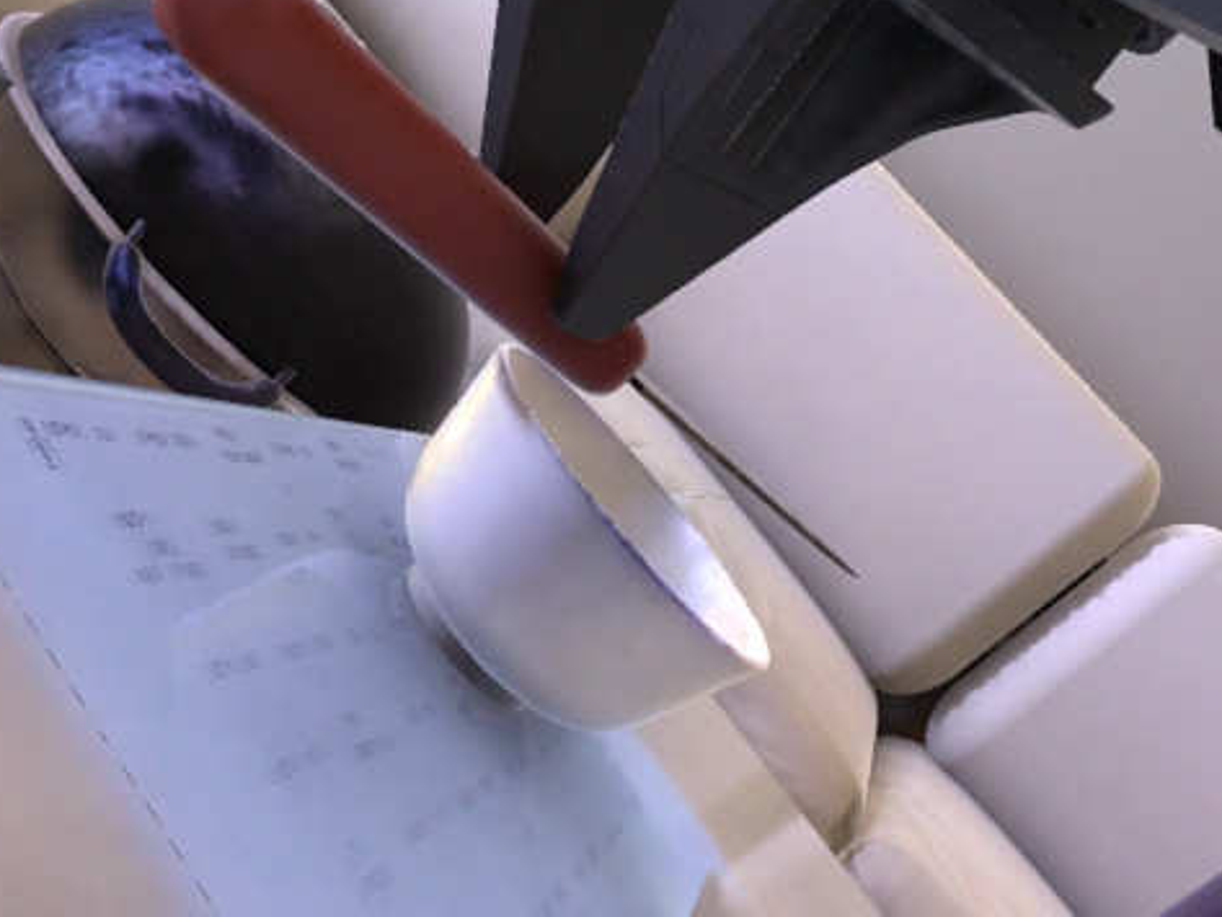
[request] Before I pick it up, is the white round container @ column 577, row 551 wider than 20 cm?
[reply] No
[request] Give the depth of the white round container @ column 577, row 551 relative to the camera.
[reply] 34.4 cm
